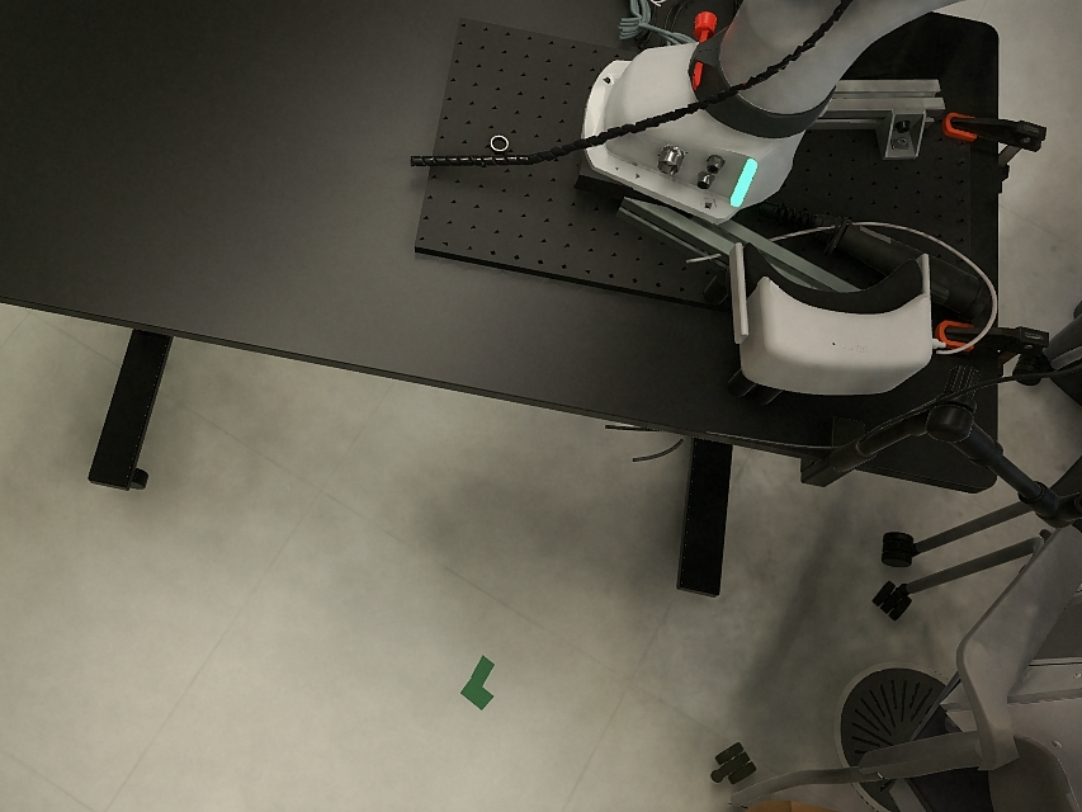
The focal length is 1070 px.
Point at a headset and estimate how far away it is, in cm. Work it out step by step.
Pixel: (779, 349)
Edges: (733, 325), (931, 306)
Size in the image = √((931 − 733)² + (325 − 306)²) = 199 px
Physical size ≈ 18.4 cm
Distance from the camera = focal length × physical size ÷ size in the image = 1070 × 18.4 ÷ 199 = 98.9 cm
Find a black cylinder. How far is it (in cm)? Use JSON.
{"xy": [854, 236], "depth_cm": 112.9}
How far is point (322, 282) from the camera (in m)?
1.116
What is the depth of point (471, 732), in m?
1.715
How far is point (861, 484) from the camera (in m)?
1.912
